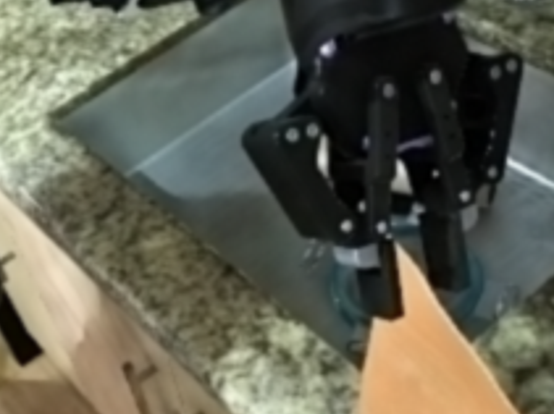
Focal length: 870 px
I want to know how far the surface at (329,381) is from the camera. That's 69.1 centimeters.
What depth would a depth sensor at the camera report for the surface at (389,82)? I'd say 37.6 centimeters.
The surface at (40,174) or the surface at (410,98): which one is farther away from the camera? The surface at (40,174).
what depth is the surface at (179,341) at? It's about 72.9 centimeters away.
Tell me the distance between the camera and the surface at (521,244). 97.4 centimeters, roughly.
